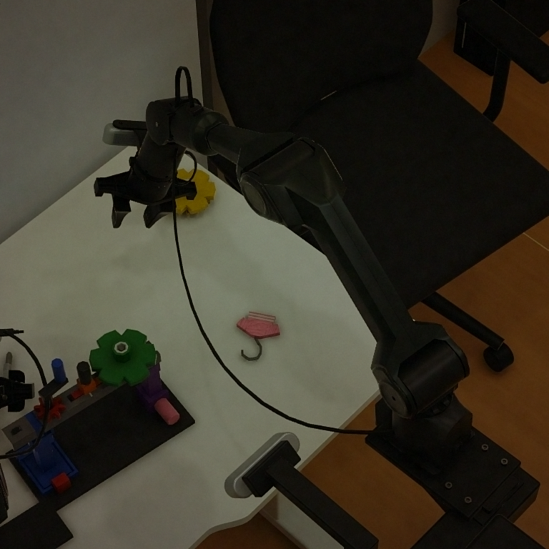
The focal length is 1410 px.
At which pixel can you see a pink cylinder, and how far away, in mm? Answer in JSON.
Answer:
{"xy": [172, 418], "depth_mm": 1934}

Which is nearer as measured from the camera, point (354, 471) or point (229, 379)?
point (229, 379)

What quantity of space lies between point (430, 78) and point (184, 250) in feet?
2.73

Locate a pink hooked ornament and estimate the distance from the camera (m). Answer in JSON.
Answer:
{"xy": [255, 329], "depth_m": 2.045}

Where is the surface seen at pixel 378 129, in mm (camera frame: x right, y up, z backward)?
(198, 276, -2679)

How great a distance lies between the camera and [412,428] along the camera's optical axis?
1683 mm

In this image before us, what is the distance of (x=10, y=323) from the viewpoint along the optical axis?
206.6 cm

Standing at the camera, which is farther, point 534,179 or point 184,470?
point 534,179

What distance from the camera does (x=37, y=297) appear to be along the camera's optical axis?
2093mm

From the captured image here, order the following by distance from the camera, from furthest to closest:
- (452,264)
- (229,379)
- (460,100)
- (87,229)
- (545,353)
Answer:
(545,353)
(460,100)
(452,264)
(87,229)
(229,379)

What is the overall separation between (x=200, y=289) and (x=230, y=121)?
0.89 meters

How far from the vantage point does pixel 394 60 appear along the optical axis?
2702 mm

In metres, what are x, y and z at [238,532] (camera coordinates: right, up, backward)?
(-0.068, -0.489, -2.668)

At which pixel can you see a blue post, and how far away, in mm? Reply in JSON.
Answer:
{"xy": [47, 465], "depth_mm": 1894}

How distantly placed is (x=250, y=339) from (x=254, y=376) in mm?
64

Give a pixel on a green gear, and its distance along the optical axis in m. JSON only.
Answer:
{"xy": [132, 340], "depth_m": 1.859}

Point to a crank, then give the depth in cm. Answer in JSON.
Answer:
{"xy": [47, 389], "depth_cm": 178.8}

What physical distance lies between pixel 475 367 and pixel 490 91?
2.552 ft

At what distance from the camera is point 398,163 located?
8.624 feet

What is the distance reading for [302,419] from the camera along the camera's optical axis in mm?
1966

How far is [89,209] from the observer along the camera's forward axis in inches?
86.25

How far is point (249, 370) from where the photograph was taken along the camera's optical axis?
2014 mm
